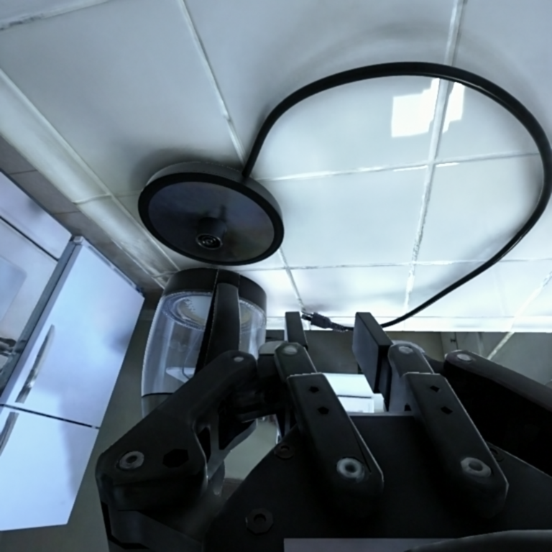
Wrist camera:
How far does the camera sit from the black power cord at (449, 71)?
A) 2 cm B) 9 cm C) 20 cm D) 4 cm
C
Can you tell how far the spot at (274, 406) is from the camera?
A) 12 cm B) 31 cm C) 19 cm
A
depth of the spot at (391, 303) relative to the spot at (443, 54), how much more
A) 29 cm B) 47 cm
A
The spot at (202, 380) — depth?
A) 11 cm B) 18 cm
A
